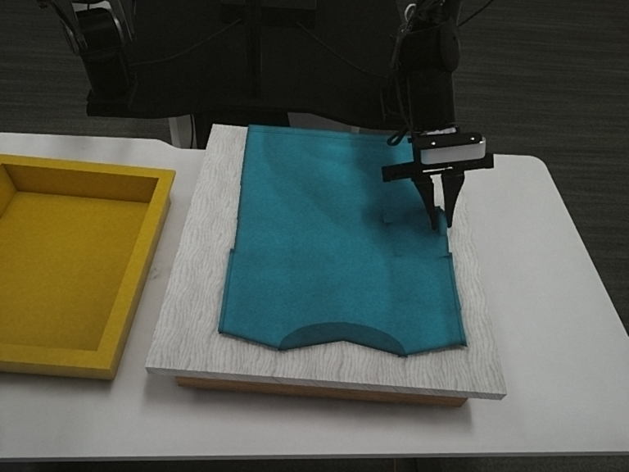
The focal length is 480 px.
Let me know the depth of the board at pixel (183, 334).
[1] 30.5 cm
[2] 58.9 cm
2
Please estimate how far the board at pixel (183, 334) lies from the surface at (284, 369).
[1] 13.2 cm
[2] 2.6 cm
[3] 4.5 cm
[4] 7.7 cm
1
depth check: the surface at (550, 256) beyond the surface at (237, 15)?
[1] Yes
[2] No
2
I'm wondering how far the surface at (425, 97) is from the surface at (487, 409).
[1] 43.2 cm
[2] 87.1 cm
1
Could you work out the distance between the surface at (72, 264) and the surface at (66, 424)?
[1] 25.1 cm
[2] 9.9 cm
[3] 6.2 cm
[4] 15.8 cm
1
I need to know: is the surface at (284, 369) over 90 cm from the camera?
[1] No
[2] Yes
1
